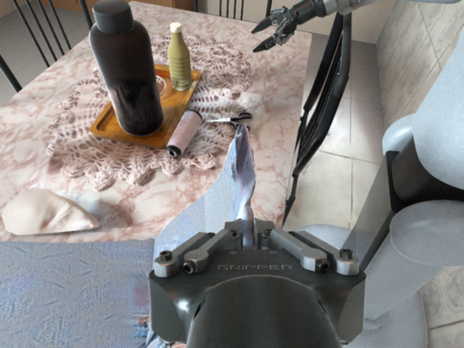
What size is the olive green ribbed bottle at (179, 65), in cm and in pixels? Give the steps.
True span ~ 15.9 cm
Edges: (176, 33), (183, 91)
Span in the image = sqrt((183 - 176)**2 + (91 - 33)**2) = 58 px
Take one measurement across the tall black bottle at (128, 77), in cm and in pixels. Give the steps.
True span ~ 10.8 cm
Edges: (104, 82), (155, 73)
Span in the image = sqrt((155 - 104)**2 + (82 - 73)**2) = 52 px
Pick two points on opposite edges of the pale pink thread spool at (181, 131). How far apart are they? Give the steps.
True span ~ 4.6 cm
Edges: (175, 128), (192, 137)
Span in the image = sqrt((192 - 175)**2 + (137 - 128)**2) = 19 px
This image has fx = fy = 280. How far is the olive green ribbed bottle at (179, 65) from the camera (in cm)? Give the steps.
Depth = focal length * true span / span in the image = 280 * 15.9 / 58 = 76.8 cm
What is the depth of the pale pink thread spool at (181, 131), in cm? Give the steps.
Depth = focal length * true span / span in the image = 280 * 4.6 / 19 = 67.8 cm
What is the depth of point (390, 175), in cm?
53.6
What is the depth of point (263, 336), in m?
0.063
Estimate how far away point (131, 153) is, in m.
0.677
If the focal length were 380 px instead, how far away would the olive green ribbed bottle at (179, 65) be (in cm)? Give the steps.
Depth = focal length * true span / span in the image = 380 * 15.9 / 58 = 104.2 cm
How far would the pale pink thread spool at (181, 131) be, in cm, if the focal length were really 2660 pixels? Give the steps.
Depth = focal length * true span / span in the image = 2660 * 4.6 / 19 = 644.0 cm
